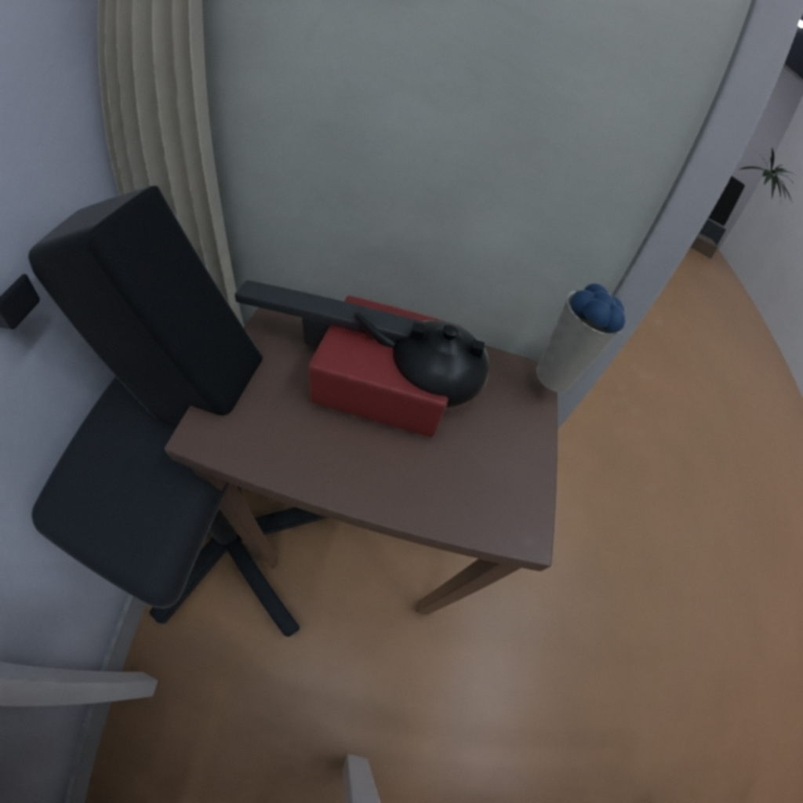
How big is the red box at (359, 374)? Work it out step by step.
Real size ≈ 13.8 cm
Endpoints: (311, 360), (447, 400)
Apparent size = sqrt((447 - 311)^2 + (400 - 360)^2) = 142 px
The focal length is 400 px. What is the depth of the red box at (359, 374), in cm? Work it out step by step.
Depth = focal length * real size / apparent size = 400 * 13.8 / 142 = 38.9 cm
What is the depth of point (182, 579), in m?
0.382
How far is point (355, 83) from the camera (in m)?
0.311
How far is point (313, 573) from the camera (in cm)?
84.2
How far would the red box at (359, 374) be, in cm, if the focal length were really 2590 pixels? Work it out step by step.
Depth = focal length * real size / apparent size = 2590 * 13.8 / 142 = 251.7 cm
